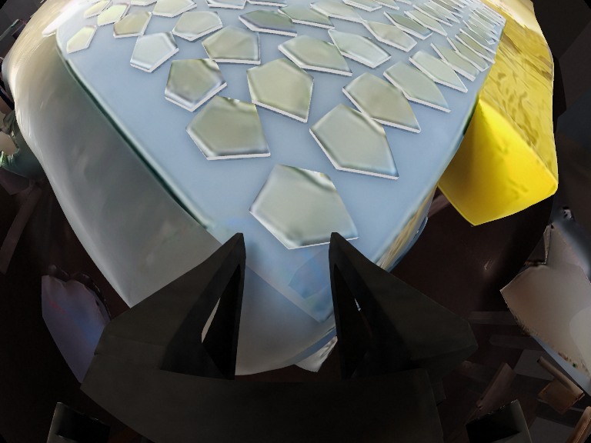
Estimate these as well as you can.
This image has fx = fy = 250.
Looking through the camera, the beige sheet near <552, 289> is about 45.1 cm away.
Looking through the camera, the spot at <187, 231> is about 13.2 cm away.
Between the spot at <268, 250> and the spot at <574, 269>, the greater distance from the camera belongs to the spot at <574, 269>.
From the viewpoint of this photo, the spot at <383, 198> is 13.5 cm away.
Between the spot at <385, 128> and the spot at <35, 169>, the object deeper in the scene is the spot at <35, 169>.
The camera is separated from the spot at <469, 88> by 16.8 cm.
The distance from the spot at <268, 250> to the beige sheet near <552, 289> is 87.4 cm.
The Euclidean distance from the spot at <385, 128> to the spot at <574, 269> measures 82.9 cm.
